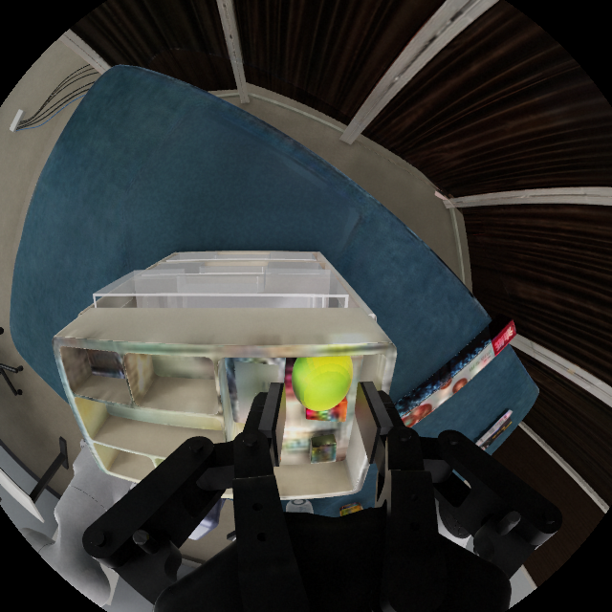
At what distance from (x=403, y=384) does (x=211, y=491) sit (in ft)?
1.360

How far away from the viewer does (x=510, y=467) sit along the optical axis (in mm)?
829

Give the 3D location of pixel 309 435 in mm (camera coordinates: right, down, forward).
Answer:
(2, 94, 166)

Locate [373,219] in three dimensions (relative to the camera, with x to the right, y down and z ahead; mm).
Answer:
(97, -124, 337)

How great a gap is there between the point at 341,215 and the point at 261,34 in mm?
661

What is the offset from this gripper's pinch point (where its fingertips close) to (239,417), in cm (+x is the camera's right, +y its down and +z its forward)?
(-4.6, 1.6, 1.6)

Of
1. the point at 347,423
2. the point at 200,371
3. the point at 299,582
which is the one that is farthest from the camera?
the point at 347,423

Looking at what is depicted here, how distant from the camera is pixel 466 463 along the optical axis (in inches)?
2.32

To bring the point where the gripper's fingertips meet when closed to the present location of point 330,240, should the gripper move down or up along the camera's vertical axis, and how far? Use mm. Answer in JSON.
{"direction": "up", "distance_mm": 139}

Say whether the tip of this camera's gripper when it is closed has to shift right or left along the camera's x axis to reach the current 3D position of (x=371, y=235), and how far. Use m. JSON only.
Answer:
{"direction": "right", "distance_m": 0.086}

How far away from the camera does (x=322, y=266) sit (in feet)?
0.905

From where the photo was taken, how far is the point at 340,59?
17.24 inches

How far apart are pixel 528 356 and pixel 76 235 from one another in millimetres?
1403

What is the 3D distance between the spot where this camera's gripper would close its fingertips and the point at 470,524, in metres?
0.088

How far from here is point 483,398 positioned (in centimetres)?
46.3

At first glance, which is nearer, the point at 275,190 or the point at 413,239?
the point at 275,190

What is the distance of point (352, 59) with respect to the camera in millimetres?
423

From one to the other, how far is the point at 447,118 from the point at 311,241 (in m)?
0.605

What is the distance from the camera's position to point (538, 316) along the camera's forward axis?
646 mm

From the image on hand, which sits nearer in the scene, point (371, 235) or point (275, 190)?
point (275, 190)

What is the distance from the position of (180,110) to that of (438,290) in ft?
1.639

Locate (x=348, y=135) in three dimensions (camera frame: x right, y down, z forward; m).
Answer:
(0.177, -0.709, 0.868)

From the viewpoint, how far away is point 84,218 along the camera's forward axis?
28.5cm

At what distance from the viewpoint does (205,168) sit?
0.968ft

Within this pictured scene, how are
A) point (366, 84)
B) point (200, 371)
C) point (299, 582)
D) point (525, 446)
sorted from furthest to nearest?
point (525, 446) → point (366, 84) → point (200, 371) → point (299, 582)

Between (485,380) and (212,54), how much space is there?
121.4cm

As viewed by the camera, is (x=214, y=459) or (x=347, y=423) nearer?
(x=214, y=459)
